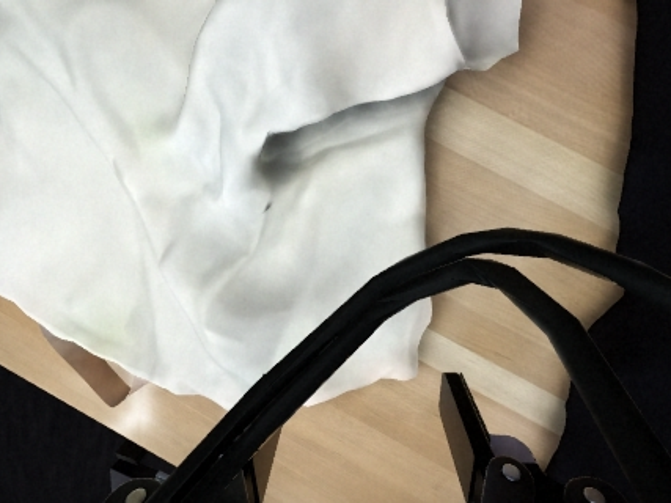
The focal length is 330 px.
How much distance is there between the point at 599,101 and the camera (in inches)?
5.91

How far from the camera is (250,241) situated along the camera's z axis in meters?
0.198

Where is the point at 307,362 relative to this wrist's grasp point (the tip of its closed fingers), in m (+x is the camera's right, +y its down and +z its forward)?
(-0.018, -0.033, -0.072)

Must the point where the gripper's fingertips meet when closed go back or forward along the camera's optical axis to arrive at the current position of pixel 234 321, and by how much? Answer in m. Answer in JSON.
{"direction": "forward", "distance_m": 0.052}

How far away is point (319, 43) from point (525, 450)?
6.56 inches

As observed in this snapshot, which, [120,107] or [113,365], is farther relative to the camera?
[113,365]

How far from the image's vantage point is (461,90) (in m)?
0.166

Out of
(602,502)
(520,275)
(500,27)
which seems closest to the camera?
(520,275)

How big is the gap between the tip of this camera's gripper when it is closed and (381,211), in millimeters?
90

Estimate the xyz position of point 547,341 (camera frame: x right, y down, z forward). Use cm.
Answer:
(13.3, 5.6, 19.7)

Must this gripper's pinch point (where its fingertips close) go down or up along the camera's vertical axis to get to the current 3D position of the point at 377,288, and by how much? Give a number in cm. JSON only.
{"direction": "up", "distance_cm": 4.8}

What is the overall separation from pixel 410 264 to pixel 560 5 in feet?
0.532

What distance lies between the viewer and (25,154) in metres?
0.228

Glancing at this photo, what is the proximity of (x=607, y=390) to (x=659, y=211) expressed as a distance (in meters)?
0.158

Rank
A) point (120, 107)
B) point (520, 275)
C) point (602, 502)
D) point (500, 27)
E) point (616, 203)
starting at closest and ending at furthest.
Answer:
point (520, 275)
point (602, 502)
point (500, 27)
point (616, 203)
point (120, 107)

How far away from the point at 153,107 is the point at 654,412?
1.027 feet

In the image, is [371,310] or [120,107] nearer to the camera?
[371,310]

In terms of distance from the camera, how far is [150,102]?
19.3cm

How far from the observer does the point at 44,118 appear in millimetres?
217

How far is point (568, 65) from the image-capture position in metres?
0.149

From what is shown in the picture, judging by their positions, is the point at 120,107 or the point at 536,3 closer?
the point at 536,3

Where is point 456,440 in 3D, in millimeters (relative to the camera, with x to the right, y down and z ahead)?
(42, 66, 111)

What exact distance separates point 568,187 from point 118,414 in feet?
1.428

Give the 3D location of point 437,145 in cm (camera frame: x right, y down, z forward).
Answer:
(5.7, -5.8, 17.8)

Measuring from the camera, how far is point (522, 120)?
0.532ft

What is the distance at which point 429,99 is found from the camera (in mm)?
161

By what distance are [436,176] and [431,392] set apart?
15.4cm
